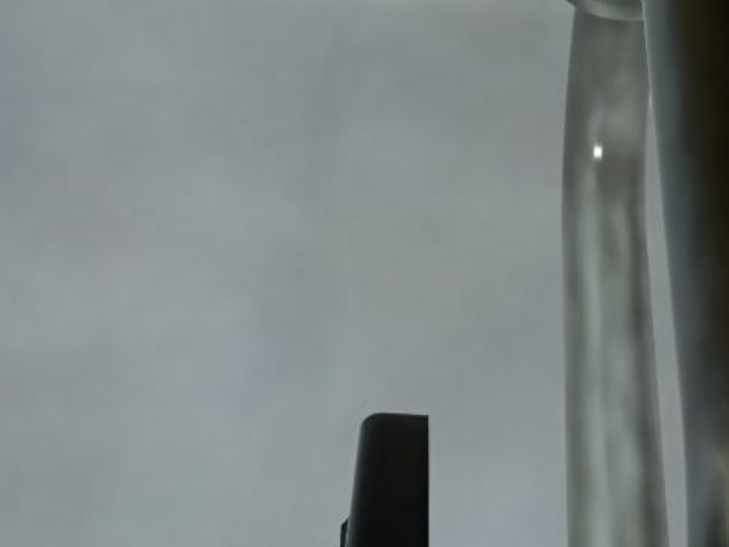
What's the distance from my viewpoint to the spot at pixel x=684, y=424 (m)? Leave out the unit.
0.159
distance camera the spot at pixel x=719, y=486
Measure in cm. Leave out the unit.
14.9
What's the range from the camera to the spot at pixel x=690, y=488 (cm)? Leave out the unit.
15.4
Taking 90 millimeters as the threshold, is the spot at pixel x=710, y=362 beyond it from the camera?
yep
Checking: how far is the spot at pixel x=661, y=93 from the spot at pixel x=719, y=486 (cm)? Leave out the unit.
5.8
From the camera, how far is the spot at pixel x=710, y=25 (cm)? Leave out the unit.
19.0
